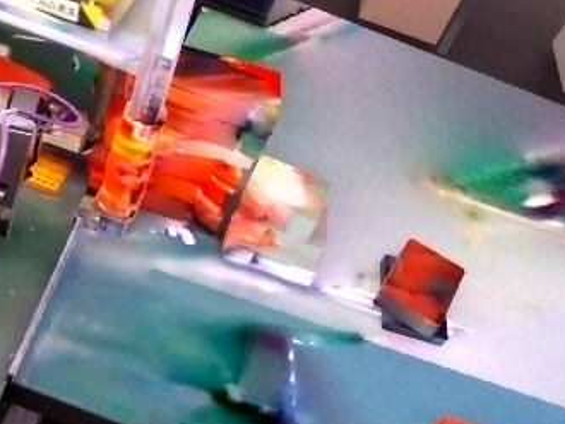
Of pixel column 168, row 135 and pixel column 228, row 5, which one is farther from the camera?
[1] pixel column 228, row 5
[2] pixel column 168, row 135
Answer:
1
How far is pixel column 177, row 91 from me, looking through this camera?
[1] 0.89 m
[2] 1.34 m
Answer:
2
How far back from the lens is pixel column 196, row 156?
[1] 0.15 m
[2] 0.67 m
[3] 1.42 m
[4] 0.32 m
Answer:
3
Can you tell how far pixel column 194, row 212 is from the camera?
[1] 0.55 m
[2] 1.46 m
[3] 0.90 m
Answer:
2
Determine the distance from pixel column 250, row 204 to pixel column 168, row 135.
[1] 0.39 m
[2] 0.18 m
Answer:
2
